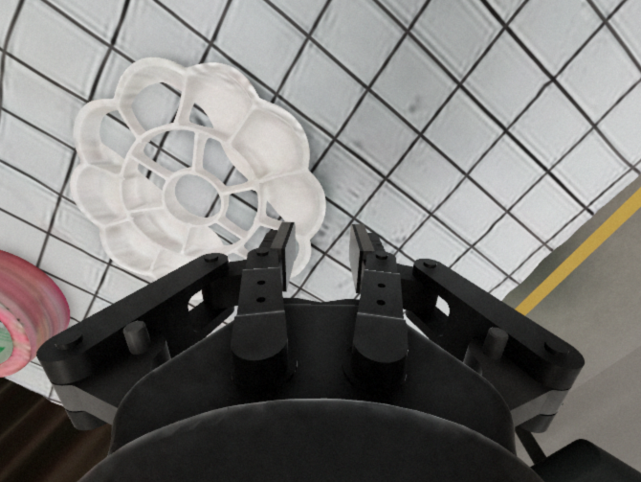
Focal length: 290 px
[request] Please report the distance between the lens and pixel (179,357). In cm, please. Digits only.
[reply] 6.8
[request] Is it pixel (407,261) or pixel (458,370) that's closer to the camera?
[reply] pixel (458,370)
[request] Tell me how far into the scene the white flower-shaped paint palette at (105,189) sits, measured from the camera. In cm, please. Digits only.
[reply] 22.5
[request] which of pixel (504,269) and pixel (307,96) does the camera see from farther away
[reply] pixel (504,269)
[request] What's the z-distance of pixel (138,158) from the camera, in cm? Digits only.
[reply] 20.5
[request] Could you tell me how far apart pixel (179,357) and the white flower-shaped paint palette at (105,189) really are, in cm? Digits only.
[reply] 21.3
